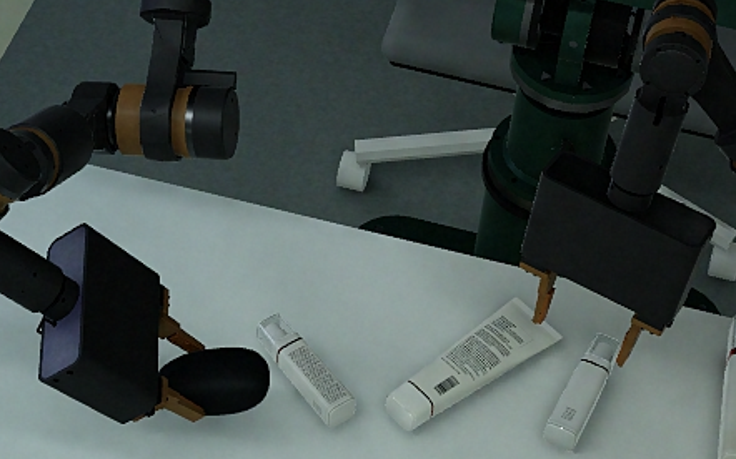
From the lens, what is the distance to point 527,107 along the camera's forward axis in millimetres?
1852

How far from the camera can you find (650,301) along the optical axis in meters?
1.51

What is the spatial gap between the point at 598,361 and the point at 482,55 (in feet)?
2.58

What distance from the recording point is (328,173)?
2848 mm

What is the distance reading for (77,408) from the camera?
1650 mm

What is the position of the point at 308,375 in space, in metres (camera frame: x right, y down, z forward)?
(-0.053, 0.130, 1.652)

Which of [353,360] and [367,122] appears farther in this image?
[367,122]

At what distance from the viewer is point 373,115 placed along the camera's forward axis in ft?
9.62

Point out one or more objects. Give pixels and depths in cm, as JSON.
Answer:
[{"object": "white squeeze tube", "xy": [468, 365], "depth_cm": 167.2}, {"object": "black computer mouse", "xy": [198, 373], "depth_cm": 155.7}, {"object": "white cosmetic bottle", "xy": [295, 355], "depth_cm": 166.6}]

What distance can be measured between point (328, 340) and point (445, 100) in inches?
51.01

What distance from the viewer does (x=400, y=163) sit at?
9.416ft

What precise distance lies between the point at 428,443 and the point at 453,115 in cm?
134.9

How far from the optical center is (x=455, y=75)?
2410mm

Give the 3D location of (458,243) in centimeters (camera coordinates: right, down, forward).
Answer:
(12.0, 1.9, 244.3)

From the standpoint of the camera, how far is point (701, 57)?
4.600 ft

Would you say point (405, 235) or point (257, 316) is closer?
point (257, 316)

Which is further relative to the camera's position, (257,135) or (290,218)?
(257,135)

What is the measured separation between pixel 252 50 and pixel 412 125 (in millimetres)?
301
